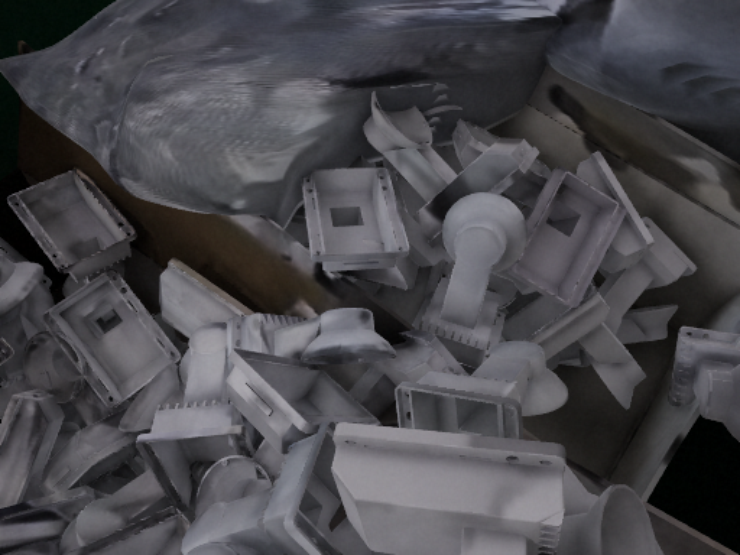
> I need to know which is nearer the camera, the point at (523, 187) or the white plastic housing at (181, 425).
the white plastic housing at (181, 425)
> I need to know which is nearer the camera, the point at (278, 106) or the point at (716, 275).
the point at (278, 106)
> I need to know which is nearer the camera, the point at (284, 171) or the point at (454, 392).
the point at (454, 392)
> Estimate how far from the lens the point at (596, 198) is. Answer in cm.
71.2 cm
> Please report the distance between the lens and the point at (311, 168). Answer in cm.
66.6 cm
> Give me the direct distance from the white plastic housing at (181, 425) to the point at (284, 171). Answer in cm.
25.9 cm
